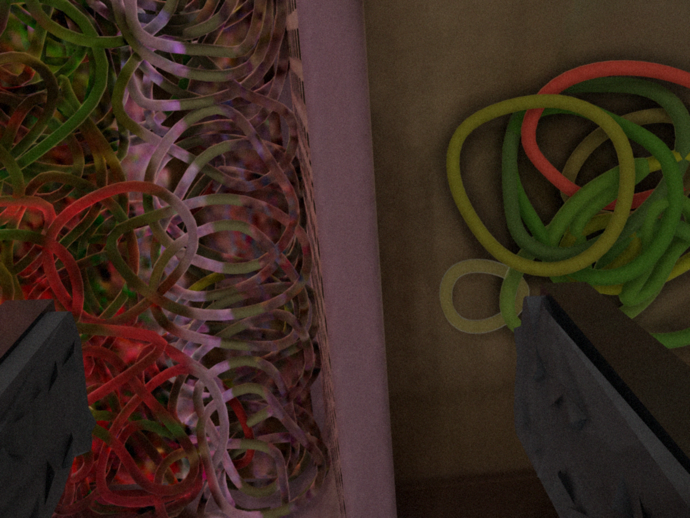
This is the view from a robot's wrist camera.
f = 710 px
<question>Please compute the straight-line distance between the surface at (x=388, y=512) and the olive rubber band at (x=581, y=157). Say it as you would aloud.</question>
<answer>Seventy-eight millimetres.</answer>
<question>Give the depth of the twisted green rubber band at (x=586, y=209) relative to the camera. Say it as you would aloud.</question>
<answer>One hundred forty millimetres.</answer>
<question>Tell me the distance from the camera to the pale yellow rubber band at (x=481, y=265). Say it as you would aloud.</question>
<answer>One hundred fifty millimetres.</answer>
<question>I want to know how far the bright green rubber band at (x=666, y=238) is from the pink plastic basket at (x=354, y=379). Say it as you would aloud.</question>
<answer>Seventy-two millimetres.</answer>
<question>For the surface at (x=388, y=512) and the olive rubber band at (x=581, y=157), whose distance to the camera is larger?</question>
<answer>The olive rubber band at (x=581, y=157).</answer>
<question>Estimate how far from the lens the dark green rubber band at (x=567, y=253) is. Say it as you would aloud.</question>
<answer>One hundred forty-one millimetres.</answer>
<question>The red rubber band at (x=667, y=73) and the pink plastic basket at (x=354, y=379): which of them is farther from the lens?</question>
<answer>The red rubber band.</answer>
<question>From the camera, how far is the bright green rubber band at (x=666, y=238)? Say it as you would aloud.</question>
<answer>One hundred thirty-eight millimetres.</answer>
